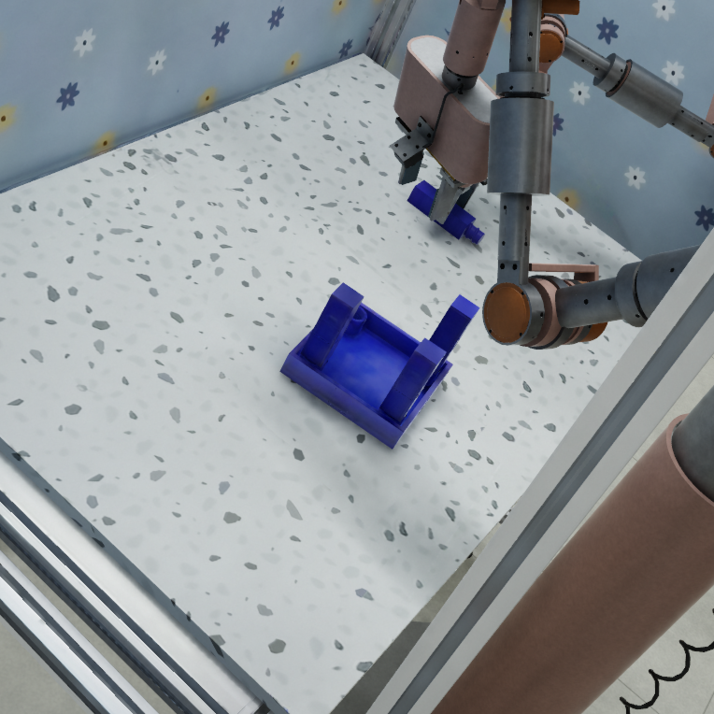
Which of these two is further from the camera: the blue leg @ (427, 351), point (279, 155)? Return JSON.
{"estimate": "point (279, 155)"}

How much is the distance from the blue leg @ (427, 351) to point (148, 505), in centimeters? No need to be exact. Return JSON.
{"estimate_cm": 35}

When you look at this photo, can you tell me which of the two, point (452, 465) or point (267, 123), is positioned farther away from the camera that took it? Return JSON.
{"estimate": "point (267, 123)"}

depth of point (139, 3)
Report lengths in centimeters. No need to be exact. Return JSON.
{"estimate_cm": 145}

